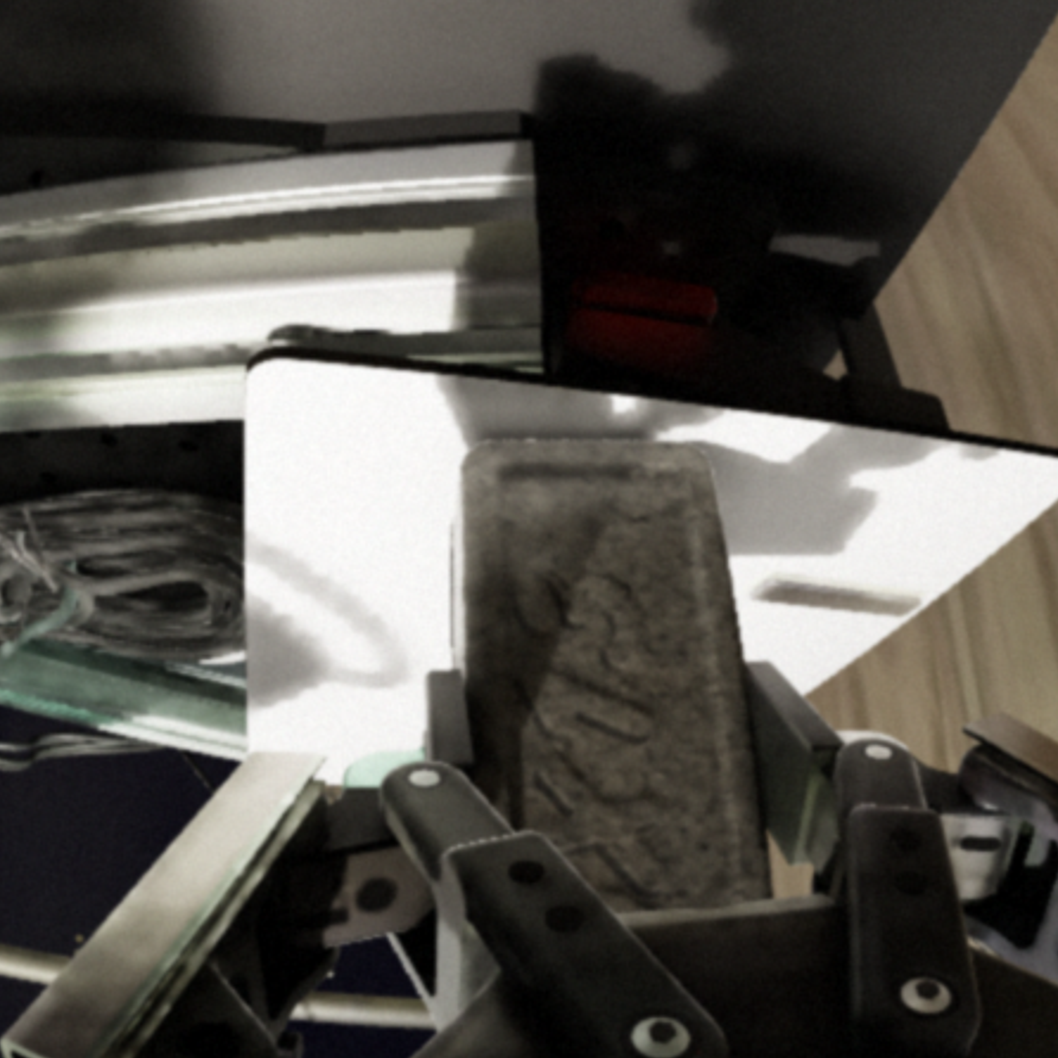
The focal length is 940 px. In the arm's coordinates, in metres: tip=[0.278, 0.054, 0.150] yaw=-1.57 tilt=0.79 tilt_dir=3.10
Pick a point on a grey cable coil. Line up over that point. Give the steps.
Grey cable coil: at (143, 625)
Spot straight below the gripper: (584, 477)
Offset right in the image ≈ -0.147 m
Offset up in the image ≈ -0.172 m
Image right, in the arm's axes = (cos(yaw), sin(yaw)) = (cos(-1.57), sin(-1.57)) = (0.001, -1.000)
Image up, in the arm's axes = (-sin(yaw), cos(yaw)) = (1.000, 0.001)
Move = offset right × image right + offset up × image up = -0.147 × (0.001, -1.000) + (-0.172) × (1.000, 0.001) = (-0.172, 0.147) m
Goal = tip + move = (0.278, 0.054) + (-0.172, 0.147) = (0.106, 0.201) m
Distance to move = √((-0.172)² + 0.147²) = 0.226 m
Lined up before the move (within 0.02 m)? 0.226 ≥ 0.02, so no
